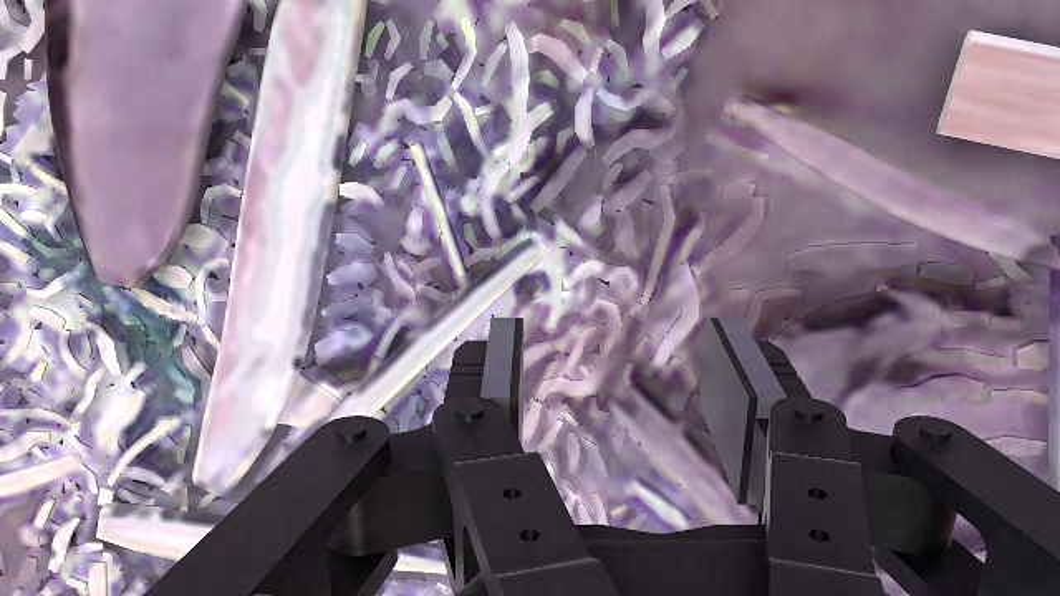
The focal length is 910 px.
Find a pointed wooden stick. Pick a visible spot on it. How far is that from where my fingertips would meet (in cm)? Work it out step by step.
Where the fingertips would meet: at (615, 370), depth ≈ 18.8 cm
Pointed wooden stick: at (1009, 105), depth ≈ 21.7 cm
Forward = object depth - fingertip depth = 21.7 - 18.8 = 2.9 cm
Right of the fingertips ≈ 9.7 cm
Down from the fingertips ≈ -6.1 cm
Distance = sqrt(forward^2 + right^2 + down^2) = sqrt(2.9^2 + 9.7^2 + (-6.1)^2) = 11.8 cm
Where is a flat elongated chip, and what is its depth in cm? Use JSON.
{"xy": [110, 126], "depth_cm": 30.3}
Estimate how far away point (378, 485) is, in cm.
14.0
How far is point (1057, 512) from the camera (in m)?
0.124
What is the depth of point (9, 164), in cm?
31.7
